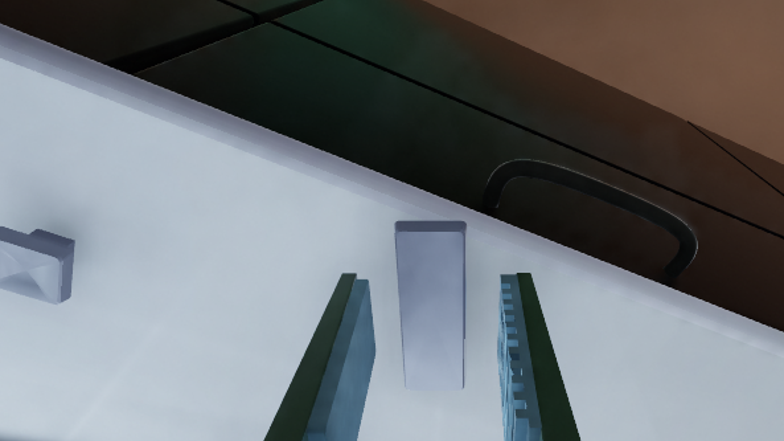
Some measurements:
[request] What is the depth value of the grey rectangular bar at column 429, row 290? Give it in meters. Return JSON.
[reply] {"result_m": 0.129}
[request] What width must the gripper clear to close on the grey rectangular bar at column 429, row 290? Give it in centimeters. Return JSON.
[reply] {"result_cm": 1.6}
